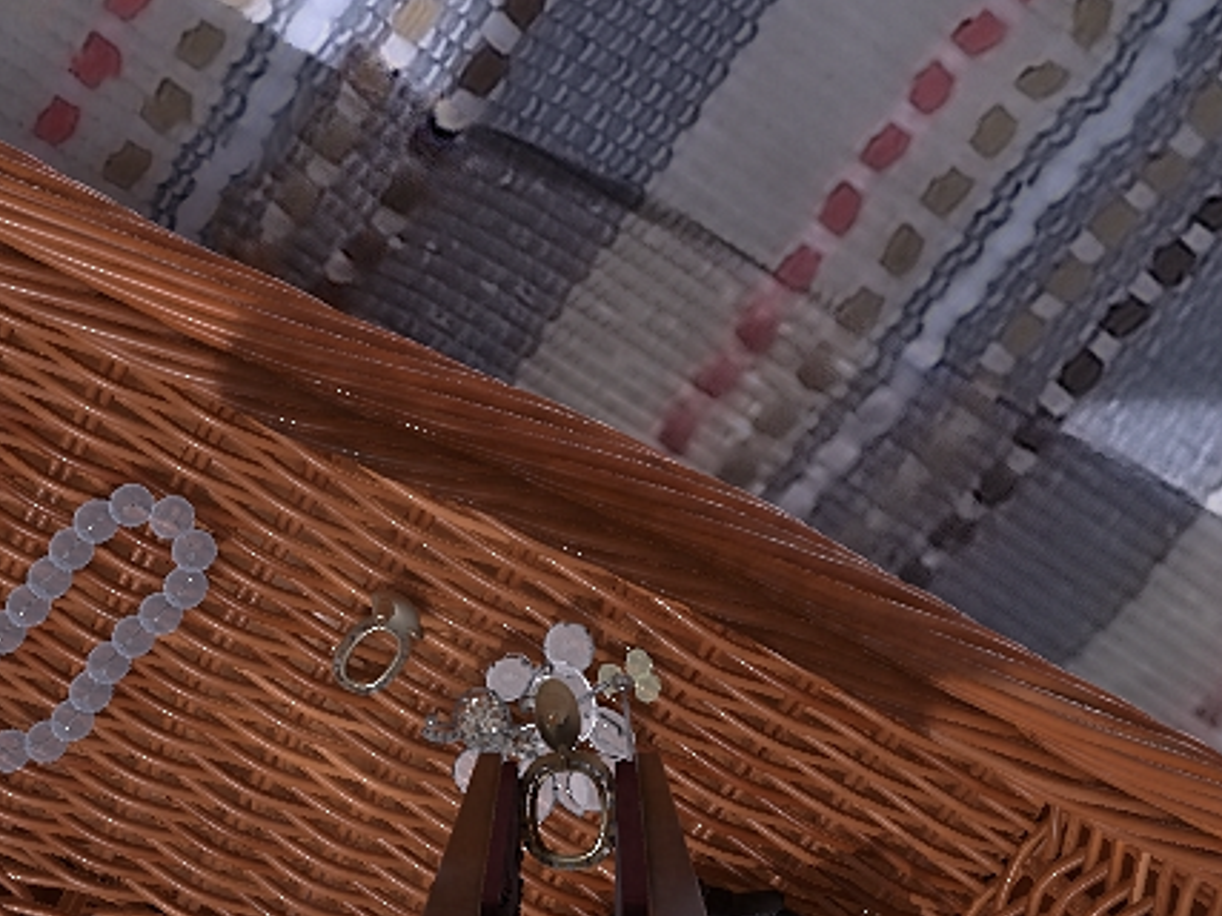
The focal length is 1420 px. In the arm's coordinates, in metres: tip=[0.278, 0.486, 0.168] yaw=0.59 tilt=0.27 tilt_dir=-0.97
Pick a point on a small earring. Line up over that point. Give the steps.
Small earring: at (384, 616)
Going straight down, the gripper lands at: (572, 574)
Gap right in the image ≈ -0.034 m
Gap up in the image ≈ -0.002 m
Image right, in the arm's axes = (cos(yaw), sin(yaw)) = (cos(0.59), sin(0.59)) = (0.831, 0.556)
Image up, in the arm's axes = (-sin(yaw), cos(yaw)) = (-0.556, 0.831)
Move = gap right * image right + gap up * image up = -0.034 * (0.831, 0.556) + (-0.002) * (-0.556, 0.831) = (-0.027, -0.021) m
New position = tip + move = (0.278, 0.486) + (-0.027, -0.021) = (0.251, 0.465) m
Length of the move = sqrt((-0.027)^2 + (-0.021)^2) = 0.034 m
Already lined up (within 0.02 m)? 0.034 >= 0.02, so no
